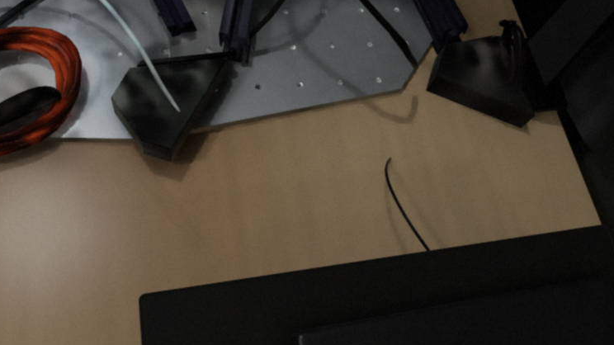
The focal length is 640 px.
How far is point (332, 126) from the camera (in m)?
0.59
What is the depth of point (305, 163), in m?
0.56
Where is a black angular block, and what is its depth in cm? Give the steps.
Location: (192, 96)
Edges: (127, 70), (200, 115)
Apparent size = √((200 − 127)² + (115 − 70)²) = 86 px
Real size ≈ 6.9 cm
Depth = focal length × real size / apparent size = 640 × 6.9 / 86 = 51.3 cm
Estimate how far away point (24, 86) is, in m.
0.53
